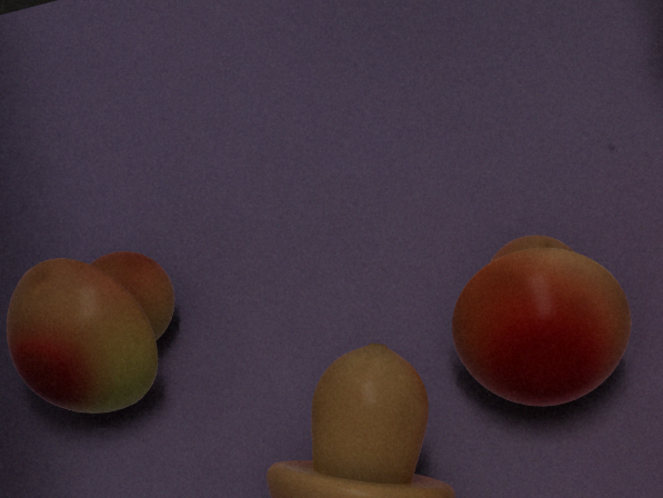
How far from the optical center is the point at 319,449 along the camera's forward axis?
1.540 feet

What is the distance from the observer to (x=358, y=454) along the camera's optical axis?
18.12 inches

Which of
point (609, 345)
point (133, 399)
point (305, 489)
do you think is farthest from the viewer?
point (133, 399)

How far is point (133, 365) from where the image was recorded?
1.687 ft

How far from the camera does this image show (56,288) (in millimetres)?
510

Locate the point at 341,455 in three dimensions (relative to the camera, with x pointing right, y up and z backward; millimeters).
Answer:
(3, -71, -462)

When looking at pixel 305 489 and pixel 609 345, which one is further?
pixel 609 345

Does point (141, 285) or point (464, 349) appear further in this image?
point (141, 285)

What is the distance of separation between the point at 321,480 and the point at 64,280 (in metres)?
0.134

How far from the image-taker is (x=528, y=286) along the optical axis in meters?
0.486

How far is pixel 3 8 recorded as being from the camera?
189.3cm

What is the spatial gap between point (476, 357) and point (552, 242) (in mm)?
60

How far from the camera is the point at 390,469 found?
0.463m

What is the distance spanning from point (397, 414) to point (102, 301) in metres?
0.125

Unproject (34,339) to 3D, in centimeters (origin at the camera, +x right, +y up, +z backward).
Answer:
(-11.3, -3.4, -50.8)

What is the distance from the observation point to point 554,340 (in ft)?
1.582

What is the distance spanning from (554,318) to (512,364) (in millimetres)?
23

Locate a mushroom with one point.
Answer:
[513, 324]
